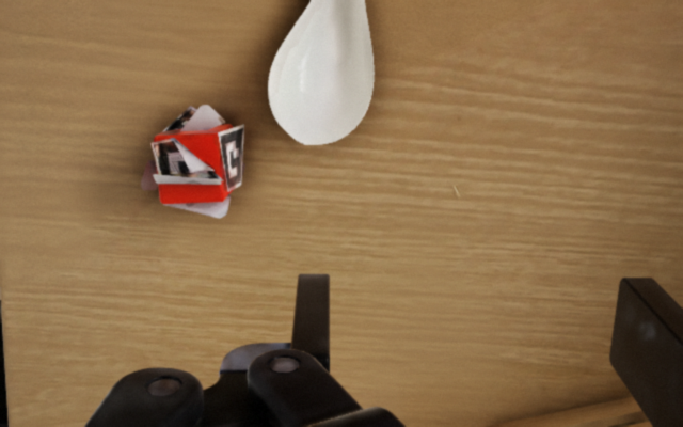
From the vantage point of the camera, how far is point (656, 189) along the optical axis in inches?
13.84

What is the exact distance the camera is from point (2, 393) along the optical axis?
122.3 centimetres

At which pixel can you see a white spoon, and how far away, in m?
[336,72], 0.336 m

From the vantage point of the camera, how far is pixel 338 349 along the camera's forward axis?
0.375m

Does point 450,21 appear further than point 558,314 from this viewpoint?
No

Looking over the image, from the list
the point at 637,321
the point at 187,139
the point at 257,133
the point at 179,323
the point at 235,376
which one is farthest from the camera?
the point at 179,323

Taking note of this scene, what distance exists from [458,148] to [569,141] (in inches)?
2.01

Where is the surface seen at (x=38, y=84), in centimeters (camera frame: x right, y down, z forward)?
(-13.8, -5.9, 34.4)

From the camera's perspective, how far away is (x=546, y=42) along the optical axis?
335 mm

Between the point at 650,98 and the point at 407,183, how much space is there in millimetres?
116

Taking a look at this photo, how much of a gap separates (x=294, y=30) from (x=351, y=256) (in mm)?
110

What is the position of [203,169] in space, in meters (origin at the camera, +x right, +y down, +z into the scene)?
(-0.057, -0.018, 0.311)

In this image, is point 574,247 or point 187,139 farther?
point 574,247

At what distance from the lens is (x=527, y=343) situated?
1.221 feet

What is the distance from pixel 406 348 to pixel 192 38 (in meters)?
0.180

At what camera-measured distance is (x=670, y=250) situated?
0.359 metres

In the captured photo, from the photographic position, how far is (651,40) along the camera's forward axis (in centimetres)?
33.4

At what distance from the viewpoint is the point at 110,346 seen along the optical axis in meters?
0.376
